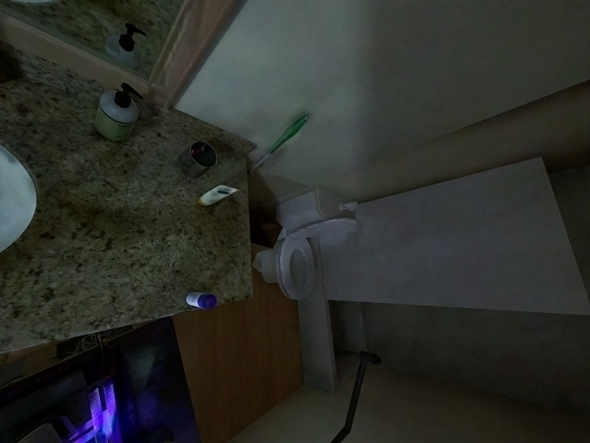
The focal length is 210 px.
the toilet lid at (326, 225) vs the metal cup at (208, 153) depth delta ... 781 mm
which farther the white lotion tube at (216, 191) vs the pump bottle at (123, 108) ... the white lotion tube
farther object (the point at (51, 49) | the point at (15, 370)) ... the point at (15, 370)
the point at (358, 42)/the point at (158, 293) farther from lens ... the point at (158, 293)
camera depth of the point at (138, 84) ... 497 mm
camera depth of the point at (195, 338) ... 1370 mm
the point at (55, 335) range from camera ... 418 mm
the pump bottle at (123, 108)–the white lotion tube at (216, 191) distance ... 262 mm
